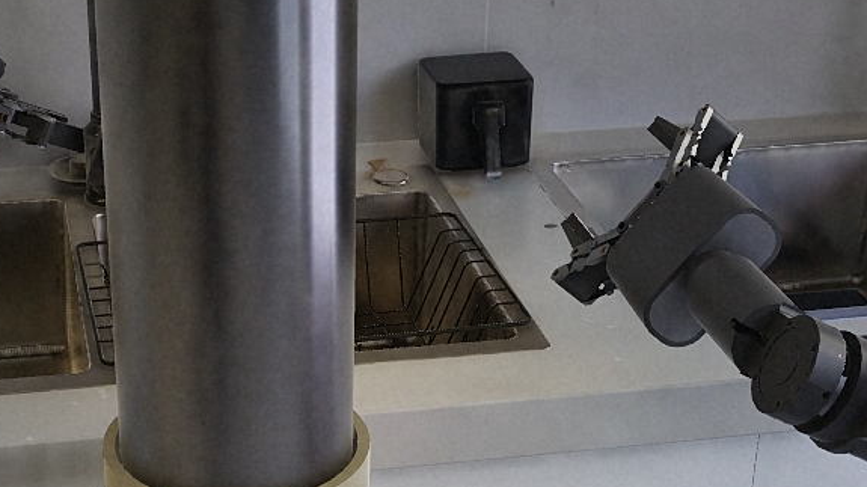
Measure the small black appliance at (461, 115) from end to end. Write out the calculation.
Actual size ≈ 12.2 cm
Opposite edges: (419, 115), (531, 115)
Size in pixels = 531 - 419 = 112 px
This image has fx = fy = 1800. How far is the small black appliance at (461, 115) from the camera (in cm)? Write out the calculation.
Depth = focal length · actual size / size in pixels = 1800 · 12.2 / 112 = 196.1 cm
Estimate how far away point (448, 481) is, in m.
1.466
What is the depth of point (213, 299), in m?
0.938
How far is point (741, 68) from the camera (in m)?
1.958
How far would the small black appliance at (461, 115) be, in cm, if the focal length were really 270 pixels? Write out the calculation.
Depth = focal length · actual size / size in pixels = 270 · 12.2 / 112 = 29.4 cm
